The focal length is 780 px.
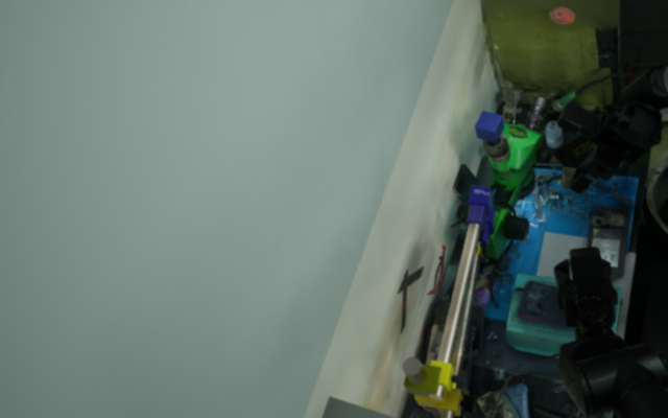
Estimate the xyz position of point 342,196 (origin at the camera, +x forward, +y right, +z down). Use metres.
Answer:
(1.191, 0.014, -0.018)

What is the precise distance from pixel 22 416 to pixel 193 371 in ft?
0.827

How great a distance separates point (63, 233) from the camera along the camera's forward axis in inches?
26.44

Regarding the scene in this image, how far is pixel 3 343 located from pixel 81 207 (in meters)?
0.131

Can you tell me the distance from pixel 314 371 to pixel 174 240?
459 millimetres

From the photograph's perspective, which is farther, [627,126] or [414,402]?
[414,402]

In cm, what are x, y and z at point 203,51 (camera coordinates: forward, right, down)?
(81.1, -13.6, -16.3)

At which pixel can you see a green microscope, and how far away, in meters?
(503, 134), 1.577 meters

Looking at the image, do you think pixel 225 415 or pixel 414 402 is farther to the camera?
pixel 414 402

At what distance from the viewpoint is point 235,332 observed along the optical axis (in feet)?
3.160

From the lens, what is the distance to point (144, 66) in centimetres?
73.2

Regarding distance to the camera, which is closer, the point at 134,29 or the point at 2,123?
the point at 2,123

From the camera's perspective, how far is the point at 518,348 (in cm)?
162.6

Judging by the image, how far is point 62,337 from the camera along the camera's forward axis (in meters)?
0.690

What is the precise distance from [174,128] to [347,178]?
1.461 ft

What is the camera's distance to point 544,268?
5.622 ft

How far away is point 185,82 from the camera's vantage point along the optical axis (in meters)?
0.792

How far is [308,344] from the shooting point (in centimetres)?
116.3
